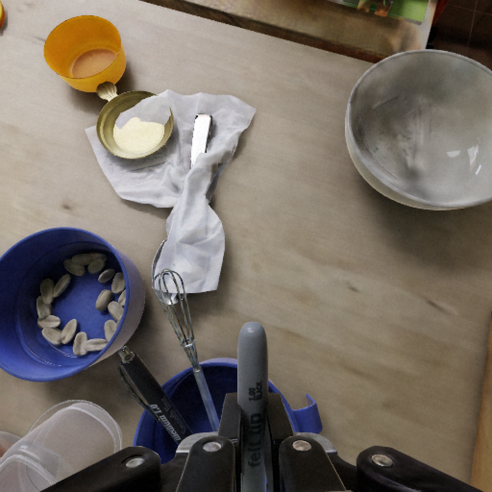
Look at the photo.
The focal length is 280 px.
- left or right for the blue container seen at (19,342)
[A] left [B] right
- [A]
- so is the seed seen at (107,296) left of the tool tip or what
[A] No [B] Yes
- [B]
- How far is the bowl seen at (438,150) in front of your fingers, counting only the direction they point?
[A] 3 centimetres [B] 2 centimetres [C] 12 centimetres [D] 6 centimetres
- [C]
